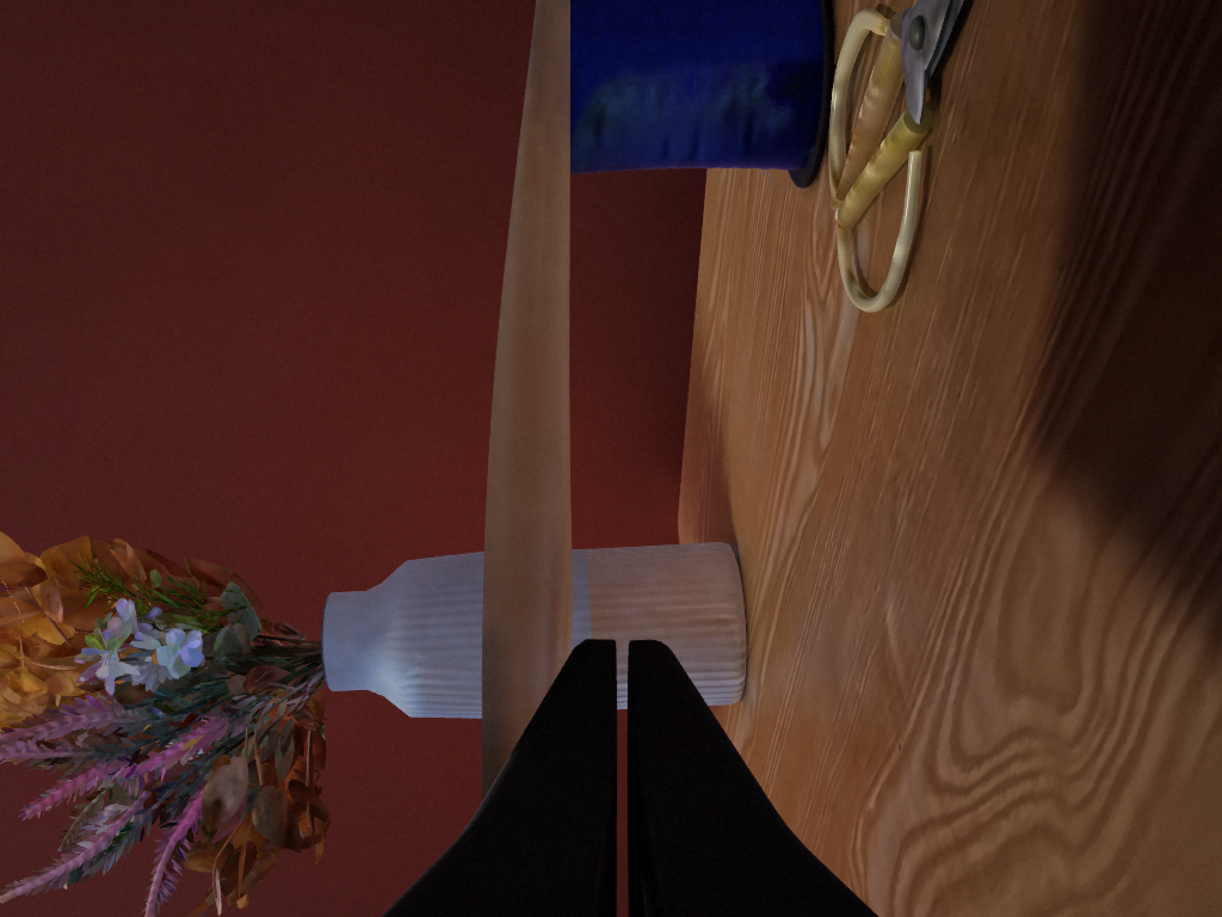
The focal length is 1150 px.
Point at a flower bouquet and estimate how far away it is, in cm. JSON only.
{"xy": [80, 669], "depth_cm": 72.3}
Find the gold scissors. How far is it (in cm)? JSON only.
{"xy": [852, 176], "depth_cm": 37.4}
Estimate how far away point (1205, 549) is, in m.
0.188
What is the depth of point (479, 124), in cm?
95.6
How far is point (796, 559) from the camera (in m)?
0.510
